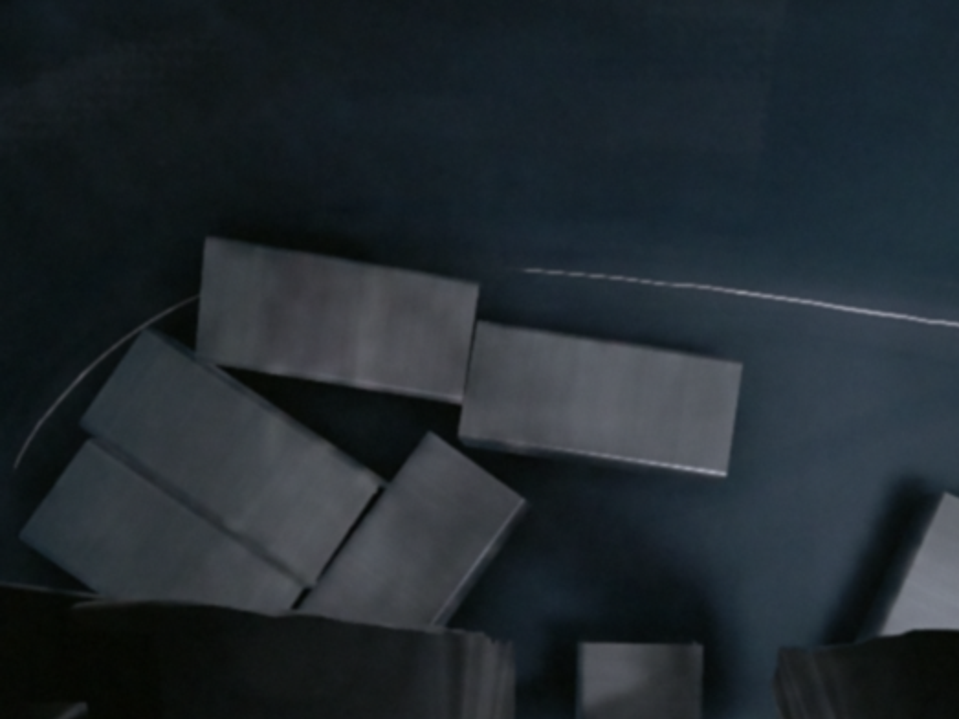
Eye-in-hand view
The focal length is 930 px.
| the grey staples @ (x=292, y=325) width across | 13 millimetres |
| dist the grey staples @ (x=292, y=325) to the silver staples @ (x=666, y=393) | 39 millimetres |
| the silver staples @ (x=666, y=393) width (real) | 13 millimetres |
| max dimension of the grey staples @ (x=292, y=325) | 28 millimetres |
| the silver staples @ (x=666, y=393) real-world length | 28 millimetres |
